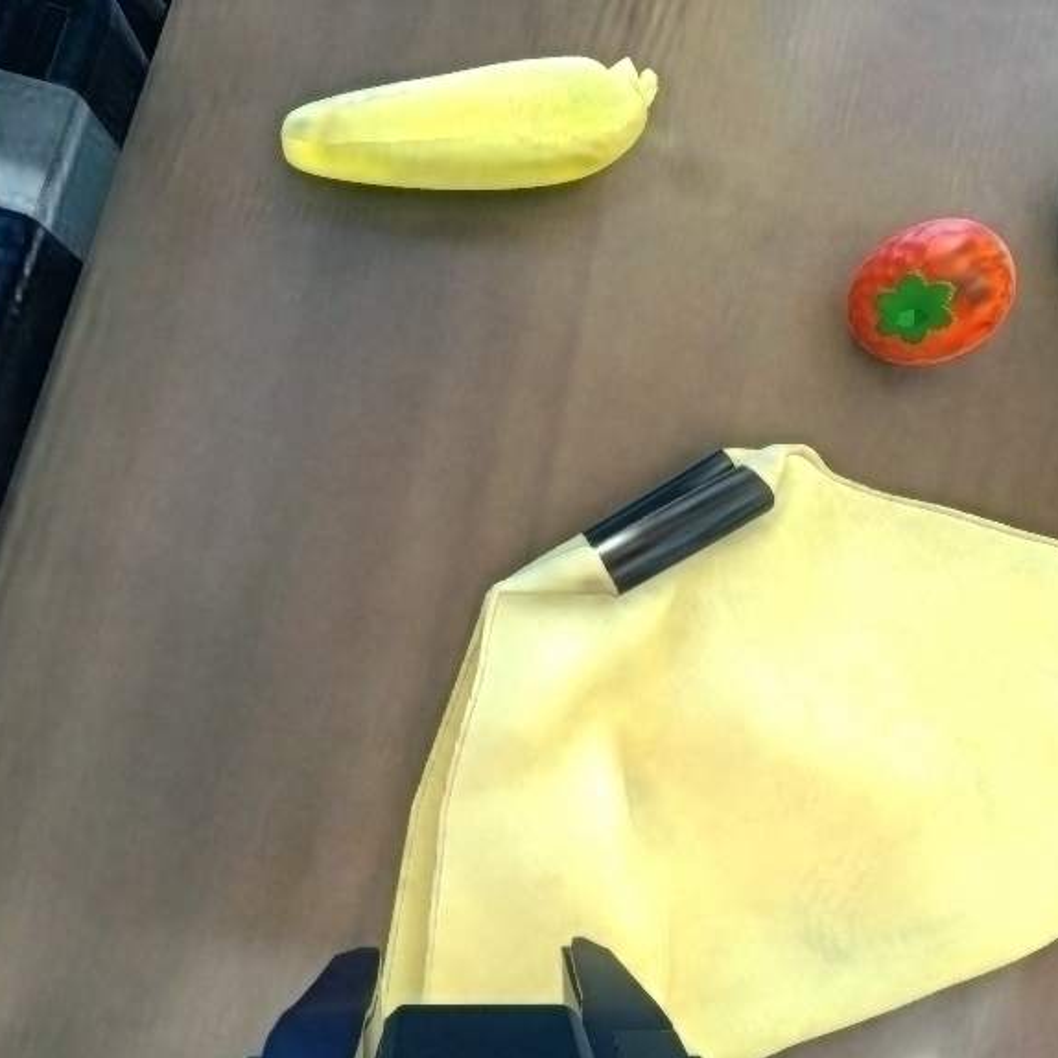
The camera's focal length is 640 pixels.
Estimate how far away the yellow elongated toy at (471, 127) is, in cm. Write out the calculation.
Physical size: about 10.4 cm
Edge pixels: (282, 143), (646, 113)
Size in pixels = sqrt((646 - 282)^2 + (143 - 113)^2) = 365 px
Distance from the camera = focal length * physical size / size in pixels = 640 * 10.4 / 365 = 18.2 cm
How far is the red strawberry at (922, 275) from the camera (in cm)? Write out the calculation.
Physical size: about 3.8 cm
Edge pixels: (900, 232), (961, 353)
Size in pixels = sqrt((961 - 900)^2 + (353 - 232)^2) = 136 px
Distance from the camera = focal length * physical size / size in pixels = 640 * 3.8 / 136 = 17.9 cm
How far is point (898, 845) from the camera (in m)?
0.176
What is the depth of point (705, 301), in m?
0.203
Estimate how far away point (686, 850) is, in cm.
18.7
